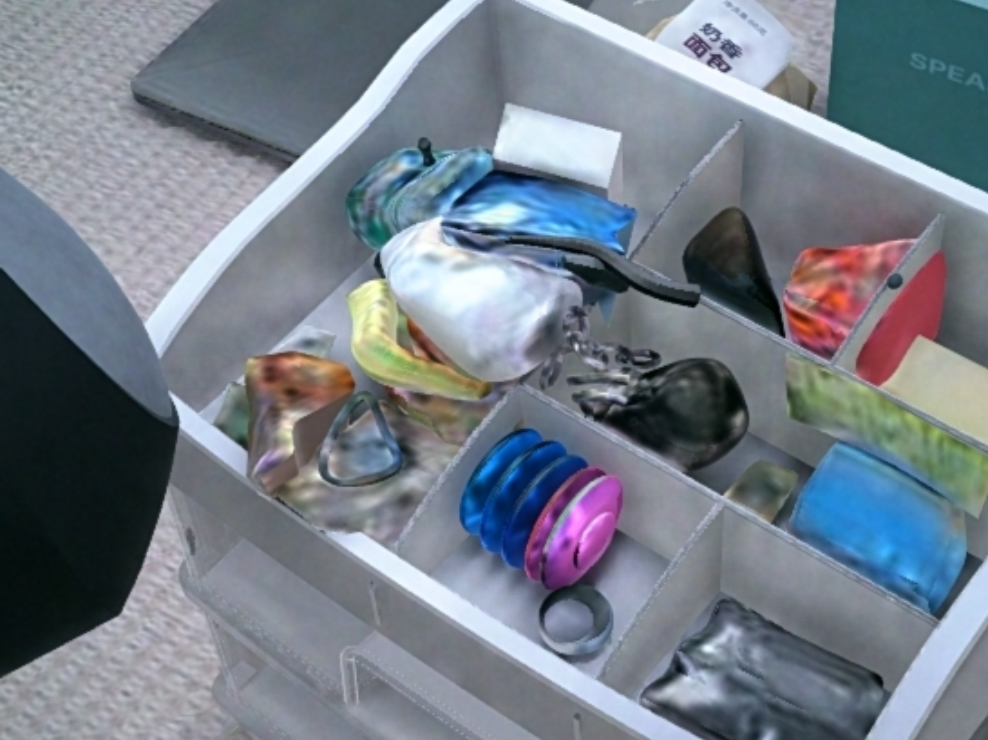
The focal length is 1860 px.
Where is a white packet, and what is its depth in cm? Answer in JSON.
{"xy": [451, 310], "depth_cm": 42.4}
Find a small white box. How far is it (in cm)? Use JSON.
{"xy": [556, 158], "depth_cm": 45.9}
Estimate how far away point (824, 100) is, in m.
0.83
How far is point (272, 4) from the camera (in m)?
0.87
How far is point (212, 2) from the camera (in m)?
0.90
